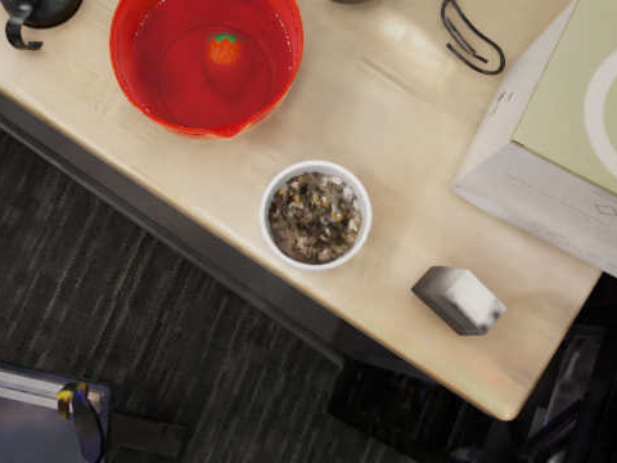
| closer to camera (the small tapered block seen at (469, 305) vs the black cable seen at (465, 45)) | the small tapered block |
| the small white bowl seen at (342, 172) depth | 21 inches |
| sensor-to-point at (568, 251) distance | 23 inches |
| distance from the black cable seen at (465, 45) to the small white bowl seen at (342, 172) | 7 inches |
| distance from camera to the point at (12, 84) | 22 inches |
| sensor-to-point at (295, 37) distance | 21 inches |
